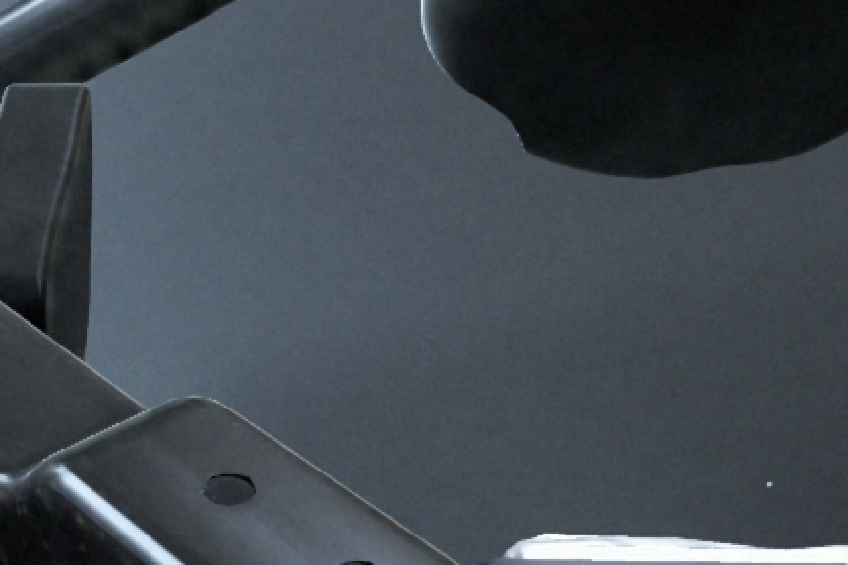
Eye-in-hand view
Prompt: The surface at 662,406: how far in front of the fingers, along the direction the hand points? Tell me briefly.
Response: 23.0 cm more.

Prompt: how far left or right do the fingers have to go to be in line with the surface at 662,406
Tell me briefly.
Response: Something like 7.9 cm right.

